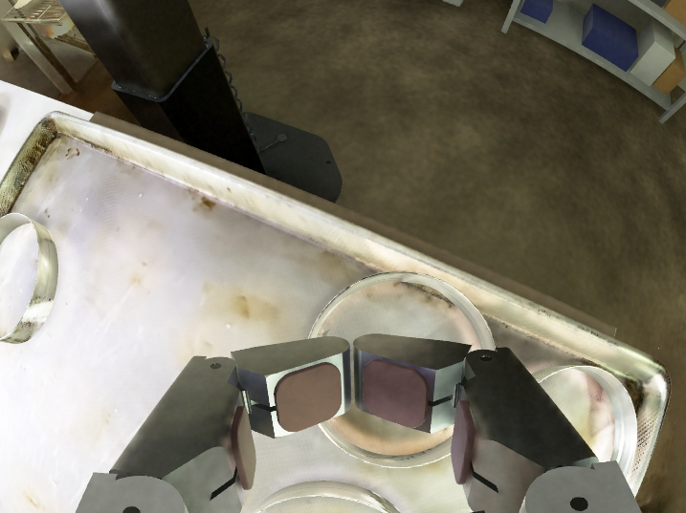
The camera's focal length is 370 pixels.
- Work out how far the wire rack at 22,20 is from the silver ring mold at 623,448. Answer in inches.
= 74.0
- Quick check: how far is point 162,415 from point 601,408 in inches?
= 11.5
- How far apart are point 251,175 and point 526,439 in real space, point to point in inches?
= 10.6
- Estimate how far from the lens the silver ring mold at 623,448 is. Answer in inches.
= 7.8
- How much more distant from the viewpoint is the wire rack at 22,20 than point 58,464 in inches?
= 23.7
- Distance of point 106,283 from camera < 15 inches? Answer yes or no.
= yes
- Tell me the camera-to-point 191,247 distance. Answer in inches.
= 10.5
